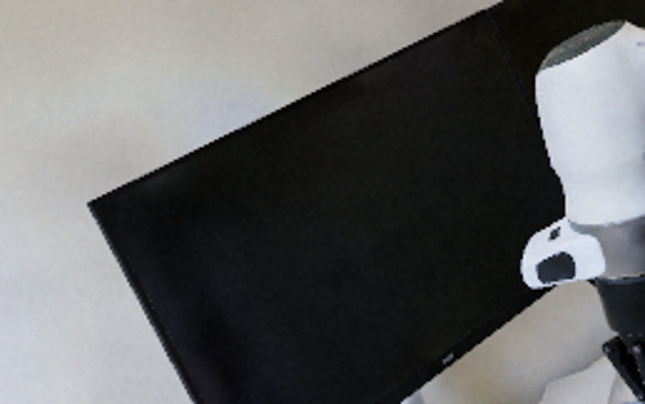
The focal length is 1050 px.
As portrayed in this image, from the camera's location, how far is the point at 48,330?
1282 mm

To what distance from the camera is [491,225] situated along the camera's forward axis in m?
1.333

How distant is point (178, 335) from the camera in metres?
1.087

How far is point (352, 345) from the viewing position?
1.194 m

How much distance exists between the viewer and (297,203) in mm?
1190

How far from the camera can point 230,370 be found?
111.1 centimetres

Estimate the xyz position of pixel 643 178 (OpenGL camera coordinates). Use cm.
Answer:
(23.5, 1.7, -76.4)

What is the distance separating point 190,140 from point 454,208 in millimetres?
352

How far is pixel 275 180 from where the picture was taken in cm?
118.0

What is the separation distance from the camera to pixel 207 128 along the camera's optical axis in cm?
138.3

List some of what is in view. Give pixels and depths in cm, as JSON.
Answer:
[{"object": "monitor", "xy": [427, 193], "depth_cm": 128.8}]

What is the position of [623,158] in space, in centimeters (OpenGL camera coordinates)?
(21.7, 3.1, -75.4)
